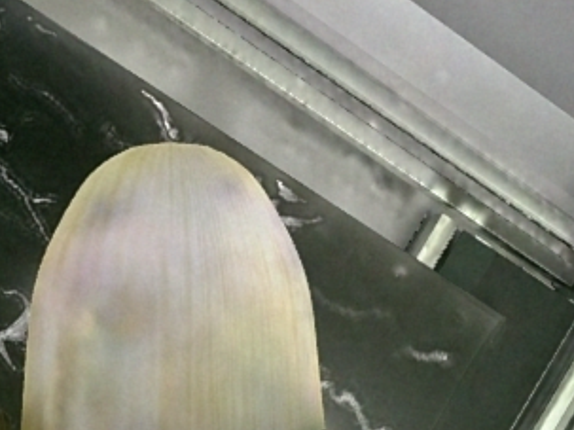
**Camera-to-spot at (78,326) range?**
It's roughly 5.0 inches from the lens.

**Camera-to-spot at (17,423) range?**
It's roughly 10.5 inches from the lens.

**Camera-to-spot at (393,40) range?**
It's roughly 13.5 inches from the lens.

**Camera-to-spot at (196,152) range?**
It's roughly 5.9 inches from the lens.

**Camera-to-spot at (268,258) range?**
It's roughly 5.5 inches from the lens.

